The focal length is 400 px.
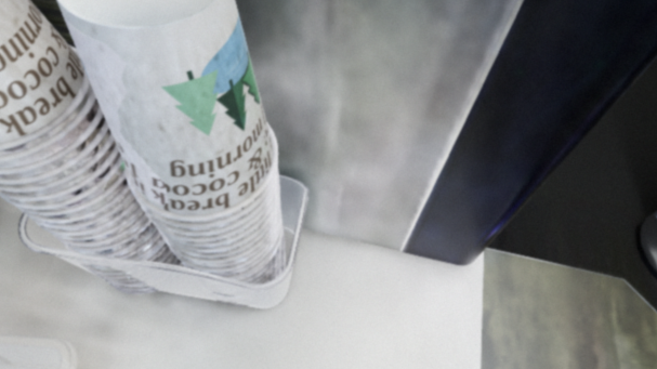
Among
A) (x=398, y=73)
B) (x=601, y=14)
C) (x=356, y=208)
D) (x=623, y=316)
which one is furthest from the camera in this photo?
(x=623, y=316)

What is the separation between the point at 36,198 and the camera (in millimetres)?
239

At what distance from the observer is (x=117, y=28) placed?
12.7 centimetres

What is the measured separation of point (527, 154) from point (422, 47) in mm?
107

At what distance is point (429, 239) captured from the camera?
383mm

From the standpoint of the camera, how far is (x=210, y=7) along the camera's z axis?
5.34 inches

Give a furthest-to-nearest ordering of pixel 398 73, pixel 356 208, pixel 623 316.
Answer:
1. pixel 623 316
2. pixel 356 208
3. pixel 398 73

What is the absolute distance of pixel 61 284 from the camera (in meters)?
0.393

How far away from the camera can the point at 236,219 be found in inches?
8.99

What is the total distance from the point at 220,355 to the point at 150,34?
0.313 m

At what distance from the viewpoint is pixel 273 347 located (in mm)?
367

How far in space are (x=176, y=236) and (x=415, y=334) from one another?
0.248 metres

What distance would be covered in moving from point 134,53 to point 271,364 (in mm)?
306

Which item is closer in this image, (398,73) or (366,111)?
(398,73)

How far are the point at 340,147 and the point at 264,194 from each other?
87 millimetres

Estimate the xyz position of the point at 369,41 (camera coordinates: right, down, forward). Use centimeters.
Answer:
(2.3, -7.9, 22.0)

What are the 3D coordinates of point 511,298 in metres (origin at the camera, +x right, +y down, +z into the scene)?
(0.588, 0.365, 1.273)

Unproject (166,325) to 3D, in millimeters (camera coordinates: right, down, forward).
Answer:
(-152, 132, 375)

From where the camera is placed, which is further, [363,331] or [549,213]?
[549,213]

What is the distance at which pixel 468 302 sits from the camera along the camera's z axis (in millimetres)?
395

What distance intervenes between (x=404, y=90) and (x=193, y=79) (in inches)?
5.35

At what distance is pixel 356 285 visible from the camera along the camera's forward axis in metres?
0.401

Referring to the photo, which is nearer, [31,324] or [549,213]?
[31,324]
